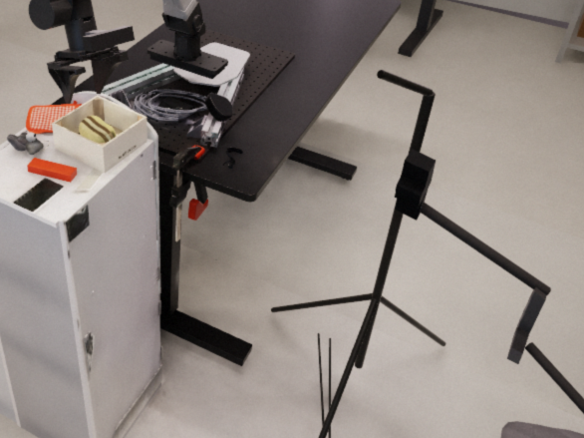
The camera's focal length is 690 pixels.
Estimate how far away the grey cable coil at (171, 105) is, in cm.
172.2
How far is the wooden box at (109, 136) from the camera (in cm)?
135.4
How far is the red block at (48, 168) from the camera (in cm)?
135.2
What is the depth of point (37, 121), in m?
1.45
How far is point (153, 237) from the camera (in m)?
1.57
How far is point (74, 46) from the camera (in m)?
1.25
